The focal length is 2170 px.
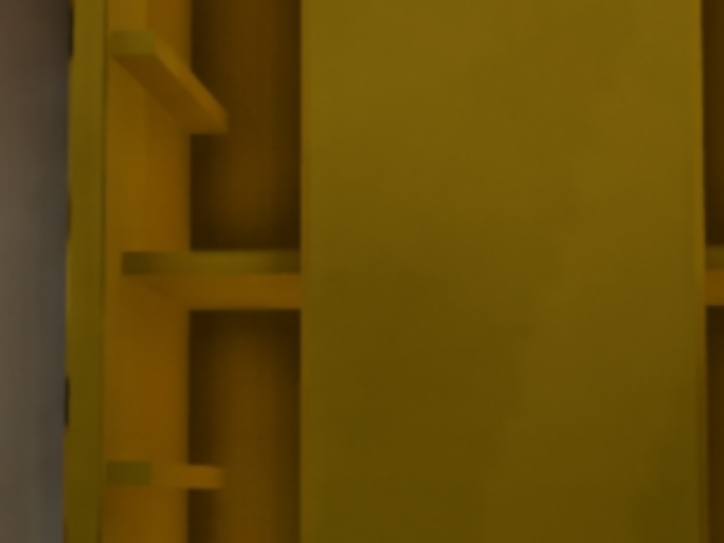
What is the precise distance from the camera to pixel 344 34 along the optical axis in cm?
8.0

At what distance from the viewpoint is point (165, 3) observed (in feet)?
0.30

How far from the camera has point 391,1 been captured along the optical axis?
3.14 inches

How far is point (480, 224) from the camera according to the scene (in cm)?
7.9

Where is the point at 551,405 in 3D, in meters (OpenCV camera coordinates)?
(0.007, 0.005, 0.078)

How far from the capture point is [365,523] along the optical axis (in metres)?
0.08

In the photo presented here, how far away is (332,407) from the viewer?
79mm

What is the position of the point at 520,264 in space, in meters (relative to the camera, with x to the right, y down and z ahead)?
(0.006, 0.000, 0.078)

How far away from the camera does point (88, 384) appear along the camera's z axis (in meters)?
0.08

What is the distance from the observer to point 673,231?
7.8 centimetres

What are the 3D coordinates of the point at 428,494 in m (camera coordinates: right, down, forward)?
(0.002, 0.008, 0.078)

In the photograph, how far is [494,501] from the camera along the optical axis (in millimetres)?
78
